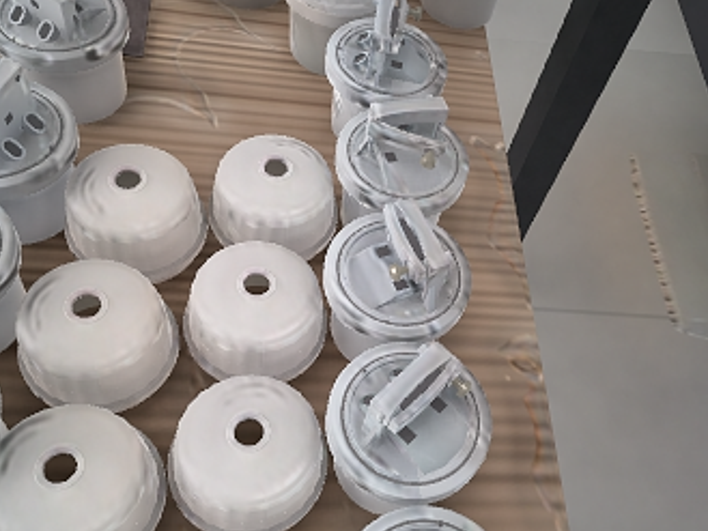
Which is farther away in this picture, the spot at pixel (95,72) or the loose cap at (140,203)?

The spot at pixel (95,72) is further.

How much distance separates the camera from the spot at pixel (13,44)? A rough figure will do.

Around 28 cm.

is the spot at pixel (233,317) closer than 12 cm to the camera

no

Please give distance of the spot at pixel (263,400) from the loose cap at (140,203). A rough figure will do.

The distance is about 8 cm.

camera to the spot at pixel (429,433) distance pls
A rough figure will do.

The depth is 21 cm.

